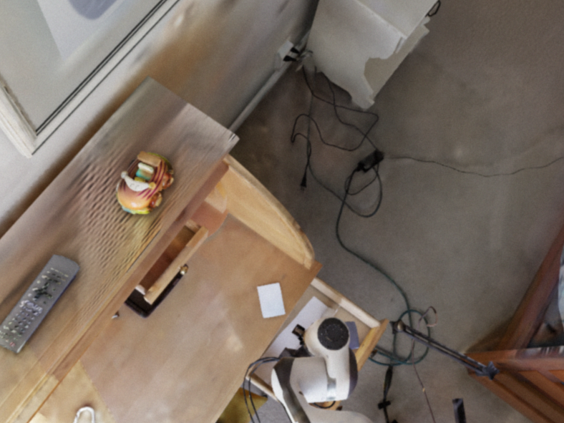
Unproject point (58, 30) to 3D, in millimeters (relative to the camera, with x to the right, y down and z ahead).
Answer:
(-351, -285, 998)

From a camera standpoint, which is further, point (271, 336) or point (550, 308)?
point (550, 308)

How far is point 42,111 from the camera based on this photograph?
1122mm

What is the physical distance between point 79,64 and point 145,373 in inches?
32.33

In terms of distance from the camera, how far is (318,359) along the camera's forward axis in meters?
1.362

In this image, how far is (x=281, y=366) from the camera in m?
1.343

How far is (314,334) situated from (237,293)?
0.390 m

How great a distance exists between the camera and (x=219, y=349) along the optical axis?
5.384ft

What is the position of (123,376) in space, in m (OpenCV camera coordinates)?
(-0.395, 0.413, 1.600)

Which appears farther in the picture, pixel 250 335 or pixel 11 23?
pixel 250 335

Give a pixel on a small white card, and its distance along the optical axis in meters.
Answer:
(270,291), 1.691 meters

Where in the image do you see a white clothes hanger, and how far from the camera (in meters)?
[92,414], 1.562 meters

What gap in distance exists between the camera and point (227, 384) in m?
1.621

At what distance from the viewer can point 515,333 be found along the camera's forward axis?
85.87 inches

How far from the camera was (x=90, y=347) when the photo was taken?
1609mm

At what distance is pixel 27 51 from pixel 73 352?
593 millimetres

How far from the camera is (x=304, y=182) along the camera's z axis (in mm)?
2575

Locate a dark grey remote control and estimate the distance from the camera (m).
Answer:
(41, 305), 1.198 m

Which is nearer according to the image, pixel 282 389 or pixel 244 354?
pixel 282 389

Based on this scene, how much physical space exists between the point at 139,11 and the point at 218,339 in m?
0.850
